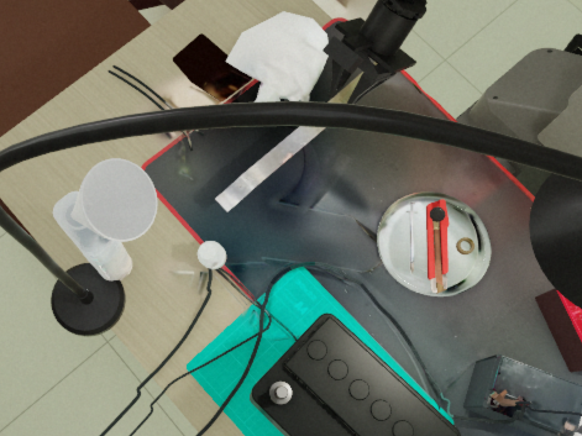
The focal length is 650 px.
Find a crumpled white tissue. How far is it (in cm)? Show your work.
Pixel: (271, 53)
Edge pixels: (237, 39), (319, 76)
Span in pixels = √((319 − 237)² + (76 − 39)²) = 90 px
True span ≈ 14.2 cm
Distance = focal length × true span / span in pixels = 650 × 14.2 / 90 = 102.6 cm
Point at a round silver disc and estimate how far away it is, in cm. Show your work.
Pixel: (393, 251)
Edge pixels: (378, 243), (490, 243)
Span in pixels = 490 − 378 = 112 px
True span ≈ 15.7 cm
Distance = focal length × true span / span in pixels = 650 × 15.7 / 112 = 91.1 cm
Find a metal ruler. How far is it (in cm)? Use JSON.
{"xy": [244, 180], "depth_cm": 90.7}
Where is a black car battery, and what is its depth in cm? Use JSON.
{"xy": [329, 393], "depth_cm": 69.5}
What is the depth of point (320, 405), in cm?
70.0
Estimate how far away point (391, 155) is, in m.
0.979
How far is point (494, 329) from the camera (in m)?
0.908
